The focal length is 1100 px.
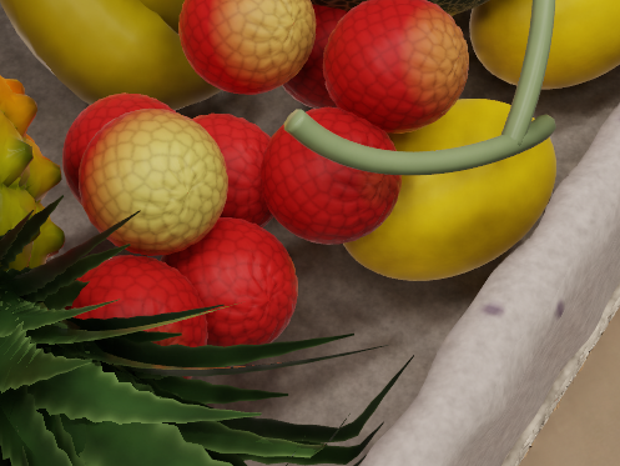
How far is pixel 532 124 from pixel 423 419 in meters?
0.113

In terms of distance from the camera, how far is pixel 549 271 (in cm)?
20.6

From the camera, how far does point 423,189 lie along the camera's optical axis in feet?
0.995

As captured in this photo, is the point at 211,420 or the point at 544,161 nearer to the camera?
the point at 211,420

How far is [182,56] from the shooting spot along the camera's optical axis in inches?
13.01

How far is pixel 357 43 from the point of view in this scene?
274mm

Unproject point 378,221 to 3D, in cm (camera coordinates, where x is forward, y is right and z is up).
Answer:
(28.4, 1.8, 0.3)

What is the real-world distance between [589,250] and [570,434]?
0.188 metres

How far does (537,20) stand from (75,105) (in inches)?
6.56

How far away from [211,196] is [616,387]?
0.200 metres

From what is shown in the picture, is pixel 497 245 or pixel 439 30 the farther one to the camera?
pixel 497 245

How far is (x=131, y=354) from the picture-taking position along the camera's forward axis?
0.226m

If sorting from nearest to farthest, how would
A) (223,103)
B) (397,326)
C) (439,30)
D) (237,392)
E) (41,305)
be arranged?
(41,305) < (237,392) < (439,30) < (397,326) < (223,103)

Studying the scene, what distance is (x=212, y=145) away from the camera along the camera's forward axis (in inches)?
10.40

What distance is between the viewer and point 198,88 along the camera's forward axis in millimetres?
338

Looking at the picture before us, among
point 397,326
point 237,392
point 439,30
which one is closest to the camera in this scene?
point 237,392

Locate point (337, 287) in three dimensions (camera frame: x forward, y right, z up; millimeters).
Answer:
(341, 8, -17)

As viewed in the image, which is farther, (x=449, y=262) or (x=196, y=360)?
(x=449, y=262)

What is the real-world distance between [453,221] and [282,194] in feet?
0.176

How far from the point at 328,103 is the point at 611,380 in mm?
154

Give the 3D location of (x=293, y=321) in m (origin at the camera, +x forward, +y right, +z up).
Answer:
(0.334, -0.005, -0.027)

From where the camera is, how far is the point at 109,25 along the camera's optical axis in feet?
1.034

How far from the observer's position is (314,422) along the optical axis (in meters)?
0.318
